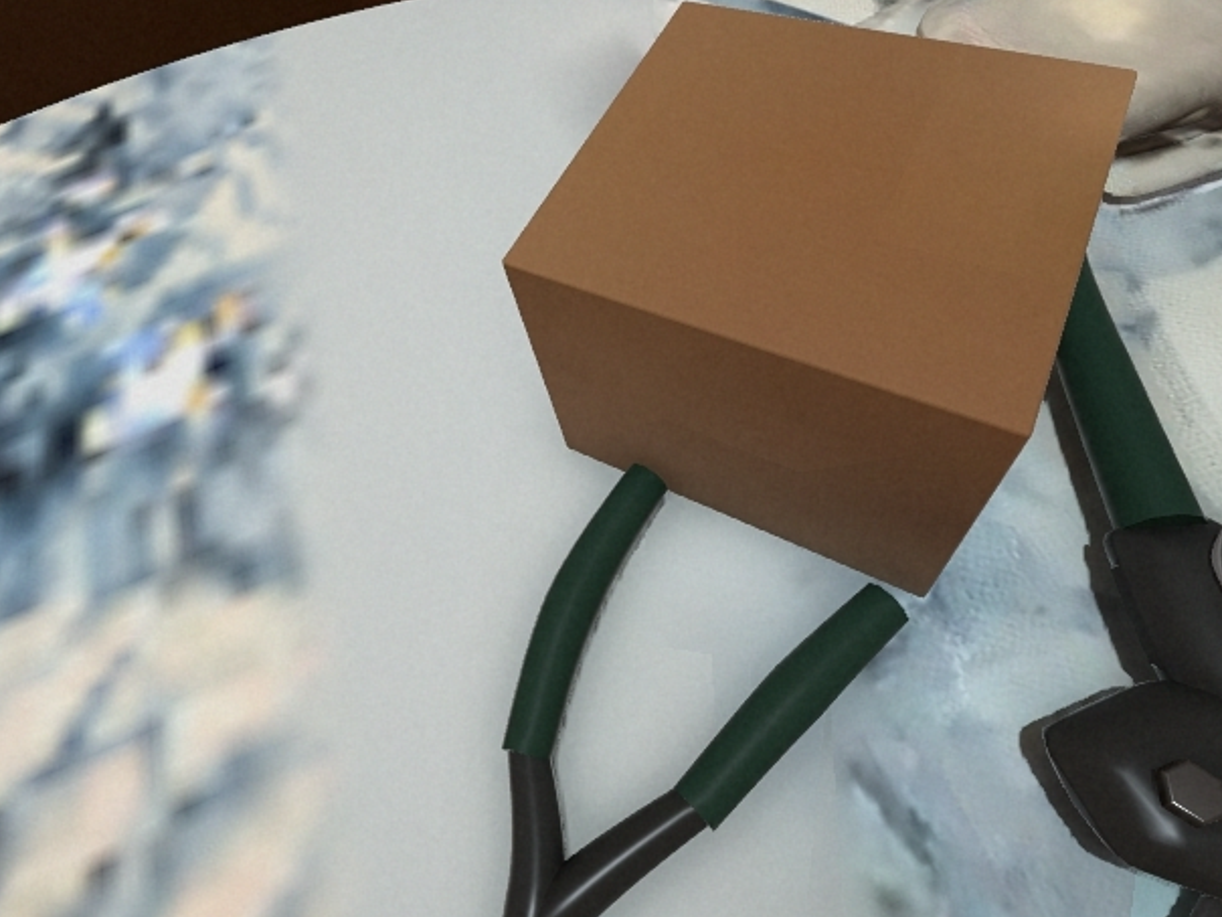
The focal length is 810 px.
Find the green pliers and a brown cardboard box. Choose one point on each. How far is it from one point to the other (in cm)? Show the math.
Green pliers: at (1178, 792), depth ~ 13.3 cm
Brown cardboard box: at (925, 213), depth ~ 14.2 cm
Difference in the image plane ~ 10.3 cm
Depth difference = 14.2 - 13.3 = 0.9 cm
Straight-line distance = sqrt(difference in the image plane**2 + depth difference**2) = sqrt(10.3**2 + 0.9**2) = 10.3 cm
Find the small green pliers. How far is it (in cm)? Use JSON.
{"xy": [563, 891], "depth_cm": 15.3}
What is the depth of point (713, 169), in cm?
15.7
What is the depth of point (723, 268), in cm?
14.3
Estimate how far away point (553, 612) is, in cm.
18.2
